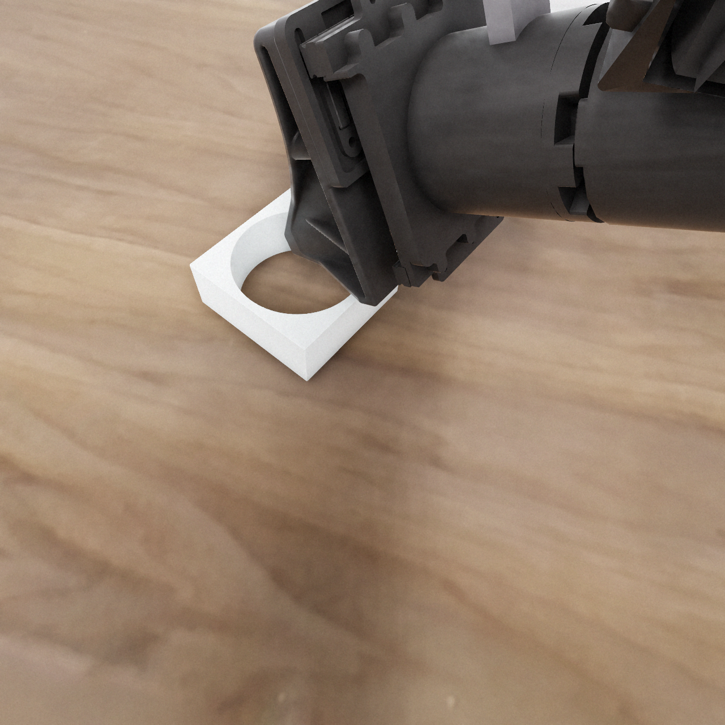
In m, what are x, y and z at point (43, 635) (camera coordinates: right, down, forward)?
(-0.115, 0.099, 0.190)

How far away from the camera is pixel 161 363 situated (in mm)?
248

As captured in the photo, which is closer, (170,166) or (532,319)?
(532,319)

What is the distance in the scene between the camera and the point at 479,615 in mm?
200

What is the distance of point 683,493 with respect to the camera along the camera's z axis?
0.229 meters

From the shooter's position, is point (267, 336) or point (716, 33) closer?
point (716, 33)

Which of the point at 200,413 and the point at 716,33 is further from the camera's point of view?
the point at 200,413

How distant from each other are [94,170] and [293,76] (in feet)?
0.692

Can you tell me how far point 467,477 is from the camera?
0.227 m

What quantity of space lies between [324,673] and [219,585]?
5.0 cm

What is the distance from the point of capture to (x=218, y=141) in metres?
0.329

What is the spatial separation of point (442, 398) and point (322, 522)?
7.9cm

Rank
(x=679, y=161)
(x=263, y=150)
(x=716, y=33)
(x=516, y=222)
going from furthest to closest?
1. (x=263, y=150)
2. (x=516, y=222)
3. (x=679, y=161)
4. (x=716, y=33)

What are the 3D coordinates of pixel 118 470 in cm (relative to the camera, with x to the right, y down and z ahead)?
(-10.3, 4.5, 22.1)

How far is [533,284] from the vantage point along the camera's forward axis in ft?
0.930

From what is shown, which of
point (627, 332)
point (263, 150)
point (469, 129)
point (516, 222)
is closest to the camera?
point (469, 129)

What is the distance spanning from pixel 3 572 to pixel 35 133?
0.262m

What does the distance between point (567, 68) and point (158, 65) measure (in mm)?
333

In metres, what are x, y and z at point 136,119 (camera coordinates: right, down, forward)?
(-0.144, -0.155, 0.336)

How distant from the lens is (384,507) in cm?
21.9

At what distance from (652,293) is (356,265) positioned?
7.14 inches

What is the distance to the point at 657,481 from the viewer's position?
0.231 m

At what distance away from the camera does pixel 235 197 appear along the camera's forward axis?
1.002 feet
